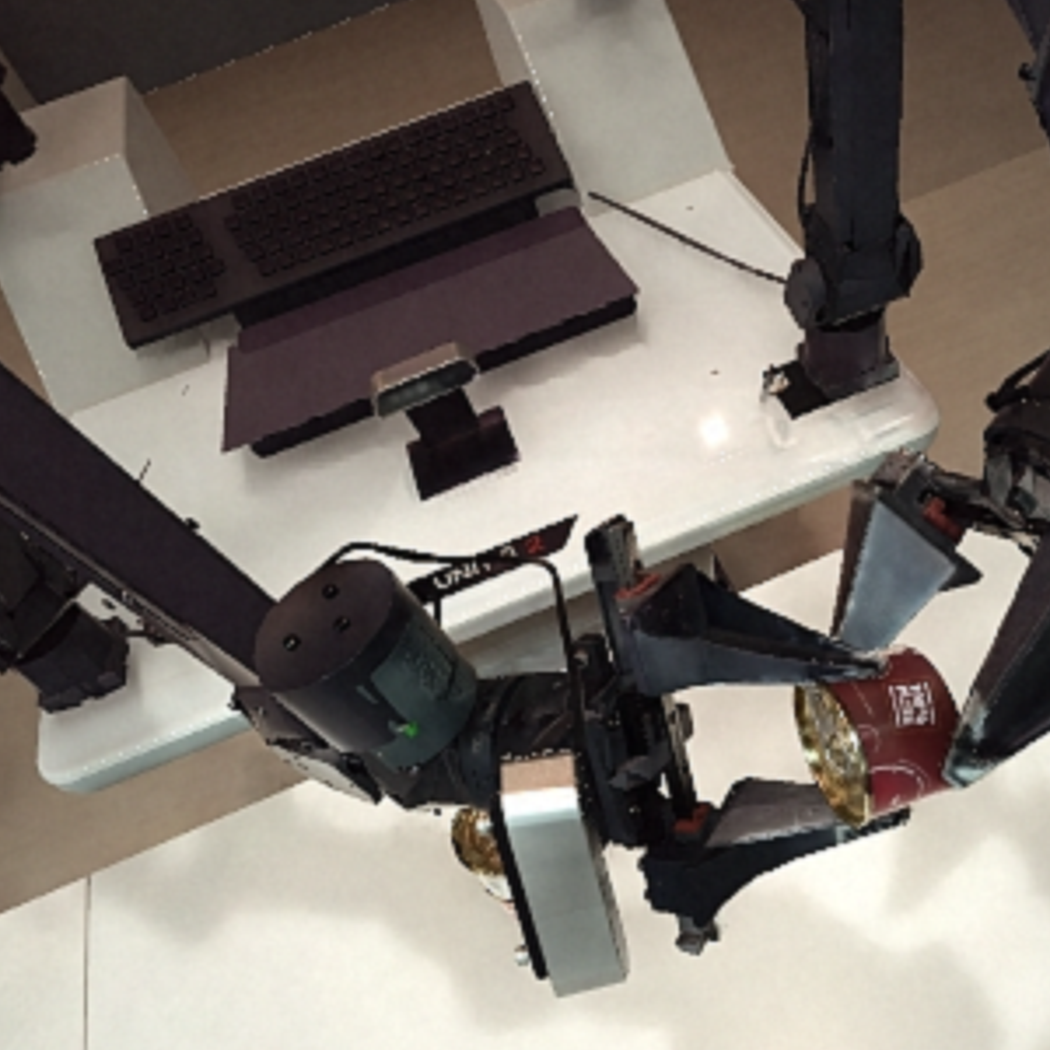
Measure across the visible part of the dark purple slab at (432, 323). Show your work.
Physical size ≈ 35.5 cm
Endpoints: (224, 405), (611, 254)
Apparent size = sqrt((611 - 224)^2 + (405 - 254)^2) = 415 px
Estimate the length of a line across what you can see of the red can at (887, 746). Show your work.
Physical size ≈ 4.3 cm
Endpoints: (857, 682), (913, 801)
Apparent size = sqrt((913 - 857)^2 + (801 - 682)^2) = 132 px
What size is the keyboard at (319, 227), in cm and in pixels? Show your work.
Physical size ≈ 43.9 cm
Endpoints: (112, 304), (556, 141)
Apparent size = sqrt((556 - 112)^2 + (304 - 141)^2) = 473 px
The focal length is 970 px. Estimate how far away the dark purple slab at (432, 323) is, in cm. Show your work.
Depth = focal length * physical size / apparent size = 970 * 35.5 / 415 = 83.0 cm
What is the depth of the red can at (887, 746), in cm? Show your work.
Depth = focal length * physical size / apparent size = 970 * 4.3 / 132 = 31.6 cm
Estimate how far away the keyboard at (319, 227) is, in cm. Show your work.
Depth = focal length * physical size / apparent size = 970 * 43.9 / 473 = 90.0 cm
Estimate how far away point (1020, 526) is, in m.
0.327
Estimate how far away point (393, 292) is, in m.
0.906
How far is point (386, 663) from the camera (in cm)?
33.9
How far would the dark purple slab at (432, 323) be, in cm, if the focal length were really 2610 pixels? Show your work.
Depth = focal length * physical size / apparent size = 2610 * 35.5 / 415 = 223.3 cm
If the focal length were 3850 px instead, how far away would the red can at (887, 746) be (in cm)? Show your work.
Depth = focal length * physical size / apparent size = 3850 * 4.3 / 132 = 125.4 cm
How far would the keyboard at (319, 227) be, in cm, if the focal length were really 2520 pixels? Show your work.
Depth = focal length * physical size / apparent size = 2520 * 43.9 / 473 = 233.9 cm
